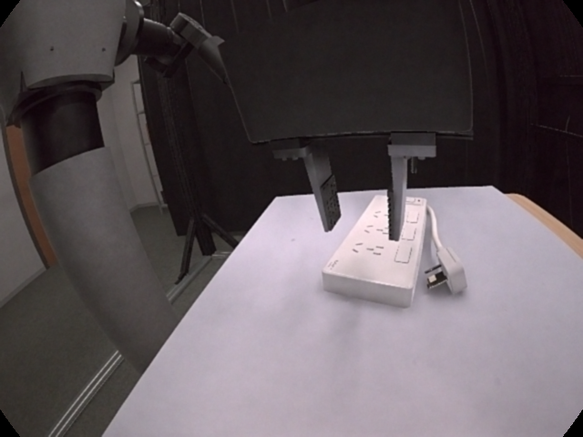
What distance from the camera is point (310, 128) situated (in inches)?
5.14

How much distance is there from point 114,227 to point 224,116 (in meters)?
1.359

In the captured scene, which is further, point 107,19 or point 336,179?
point 336,179

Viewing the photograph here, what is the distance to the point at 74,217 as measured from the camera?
259 millimetres

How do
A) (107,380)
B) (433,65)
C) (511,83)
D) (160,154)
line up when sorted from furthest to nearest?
(160,154) > (511,83) > (107,380) > (433,65)

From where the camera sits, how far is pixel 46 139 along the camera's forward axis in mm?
210

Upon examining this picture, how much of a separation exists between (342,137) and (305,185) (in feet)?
4.426

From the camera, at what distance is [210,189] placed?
5.728 ft

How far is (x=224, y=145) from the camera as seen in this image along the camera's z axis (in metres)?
1.581

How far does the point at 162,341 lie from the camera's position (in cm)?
39.7

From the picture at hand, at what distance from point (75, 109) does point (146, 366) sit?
1.655ft

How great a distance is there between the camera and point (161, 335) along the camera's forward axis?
1.304 ft

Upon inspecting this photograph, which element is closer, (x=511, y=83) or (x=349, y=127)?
(x=349, y=127)

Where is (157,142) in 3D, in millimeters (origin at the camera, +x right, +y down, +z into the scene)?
(-1049, -594, 1609)

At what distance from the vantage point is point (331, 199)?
0.176m

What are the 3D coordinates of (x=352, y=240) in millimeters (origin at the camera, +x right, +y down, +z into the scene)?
(69, 25, 261)

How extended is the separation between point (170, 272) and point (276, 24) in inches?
66.99
